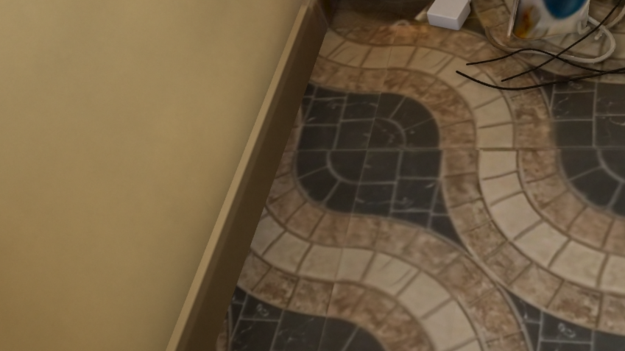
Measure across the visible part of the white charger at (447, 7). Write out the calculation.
Real size ≈ 6.2 cm
Endpoints: (435, 0), (465, 18)
Apparent size = √((465 − 435)² + (18 − 0)²) = 35 px
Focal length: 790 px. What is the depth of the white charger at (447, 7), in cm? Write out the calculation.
Depth = focal length × real size / apparent size = 790 × 6.2 / 35 = 139.9 cm
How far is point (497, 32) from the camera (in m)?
1.303
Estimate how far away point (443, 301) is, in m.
1.019
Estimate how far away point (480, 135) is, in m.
1.176
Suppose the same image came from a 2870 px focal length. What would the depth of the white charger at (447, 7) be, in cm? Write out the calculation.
Depth = focal length × real size / apparent size = 2870 × 6.2 / 35 = 508.4 cm
